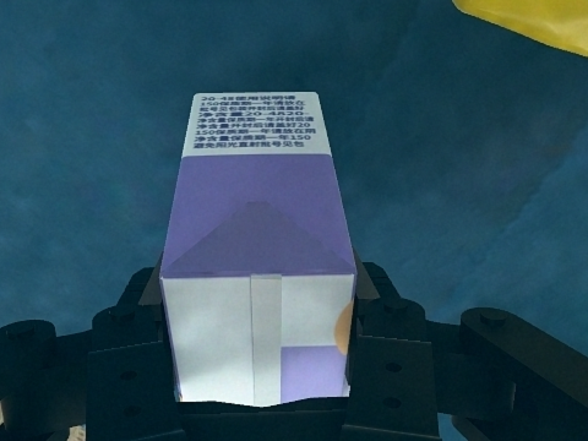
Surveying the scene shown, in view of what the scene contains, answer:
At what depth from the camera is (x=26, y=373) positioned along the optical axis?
9.8 cm

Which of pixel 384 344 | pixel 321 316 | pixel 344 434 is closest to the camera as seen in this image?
pixel 344 434

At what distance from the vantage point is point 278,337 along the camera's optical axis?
11.7cm

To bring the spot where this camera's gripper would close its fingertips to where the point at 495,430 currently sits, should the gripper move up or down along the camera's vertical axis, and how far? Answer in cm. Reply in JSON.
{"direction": "down", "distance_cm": 2.2}

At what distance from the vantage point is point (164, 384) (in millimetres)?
81

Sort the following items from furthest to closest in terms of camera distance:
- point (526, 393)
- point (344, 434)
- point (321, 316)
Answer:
point (526, 393)
point (321, 316)
point (344, 434)

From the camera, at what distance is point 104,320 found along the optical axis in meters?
0.110

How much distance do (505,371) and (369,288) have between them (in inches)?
1.41

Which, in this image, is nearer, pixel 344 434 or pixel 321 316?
pixel 344 434

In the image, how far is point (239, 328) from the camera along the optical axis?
117mm

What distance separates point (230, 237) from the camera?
0.115m

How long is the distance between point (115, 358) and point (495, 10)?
0.108m

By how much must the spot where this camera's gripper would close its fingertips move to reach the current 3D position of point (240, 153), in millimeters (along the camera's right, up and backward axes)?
(-4, 36, 10)

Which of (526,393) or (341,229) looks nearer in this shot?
(341,229)

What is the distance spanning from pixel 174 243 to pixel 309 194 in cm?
3.4

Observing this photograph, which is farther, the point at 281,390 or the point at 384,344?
the point at 281,390

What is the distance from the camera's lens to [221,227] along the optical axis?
11.7 centimetres

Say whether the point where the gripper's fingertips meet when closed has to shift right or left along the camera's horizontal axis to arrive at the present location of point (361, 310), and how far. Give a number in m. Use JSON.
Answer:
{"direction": "right", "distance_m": 0.025}

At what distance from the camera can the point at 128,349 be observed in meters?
0.090

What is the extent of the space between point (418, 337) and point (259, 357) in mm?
37

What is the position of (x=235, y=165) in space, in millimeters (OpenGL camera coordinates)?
(-15, 14, -138)

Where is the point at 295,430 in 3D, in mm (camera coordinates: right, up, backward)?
(0, -31, -80)

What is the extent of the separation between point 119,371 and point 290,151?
0.257 ft

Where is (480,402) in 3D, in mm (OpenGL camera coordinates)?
(37, -36, -110)

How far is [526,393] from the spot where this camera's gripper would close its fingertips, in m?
0.209

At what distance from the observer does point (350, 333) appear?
124mm
